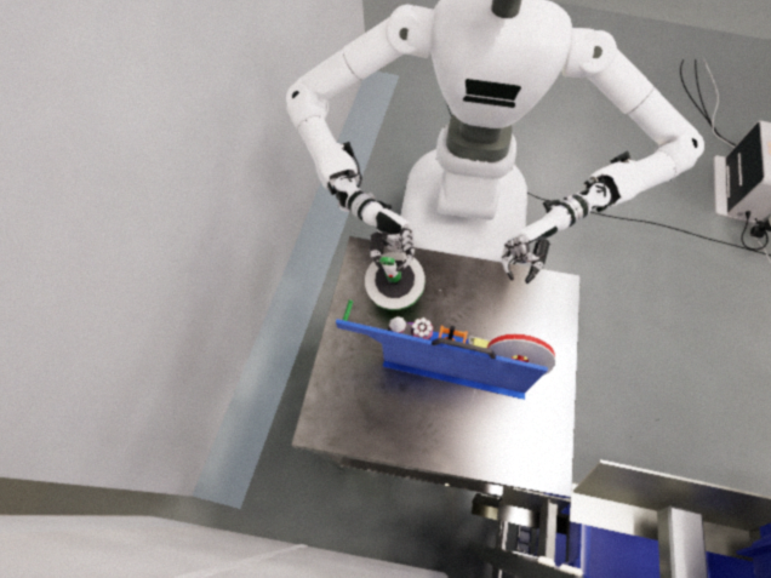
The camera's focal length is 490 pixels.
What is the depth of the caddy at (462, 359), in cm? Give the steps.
True span ≈ 42.4 cm
Opposite edges: (337, 325), (539, 380)
Span in pixels = √((539 - 337)² + (380 - 325)²) = 209 px
Depth = focal length · true span / span in pixels = 490 · 42.4 / 209 = 99.4 cm
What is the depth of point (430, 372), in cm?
111.9
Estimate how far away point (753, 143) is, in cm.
216.0
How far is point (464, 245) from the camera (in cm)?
178.1
